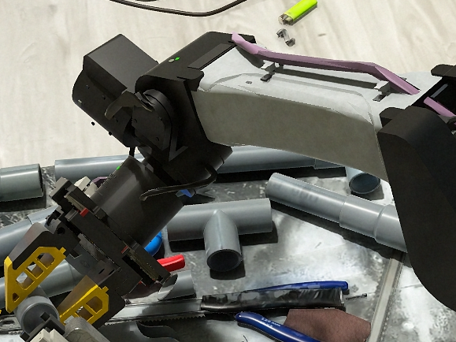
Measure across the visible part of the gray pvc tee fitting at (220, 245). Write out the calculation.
True size ≈ 6.7 cm
Opposite edges: (217, 202), (223, 271)
Size in the image = √((223 − 217)² + (271 − 202)²) = 69 px
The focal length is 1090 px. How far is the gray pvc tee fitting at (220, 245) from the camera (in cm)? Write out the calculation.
Distance = focal length × true size ÷ size in the image = 1090 × 6.7 ÷ 69 = 105.8 cm
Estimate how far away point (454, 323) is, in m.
1.006
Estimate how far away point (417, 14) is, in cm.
179.5
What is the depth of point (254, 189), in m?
1.118
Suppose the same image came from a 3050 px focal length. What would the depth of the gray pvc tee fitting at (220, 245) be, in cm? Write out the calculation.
Distance = focal length × true size ÷ size in the image = 3050 × 6.7 ÷ 69 = 296.2 cm
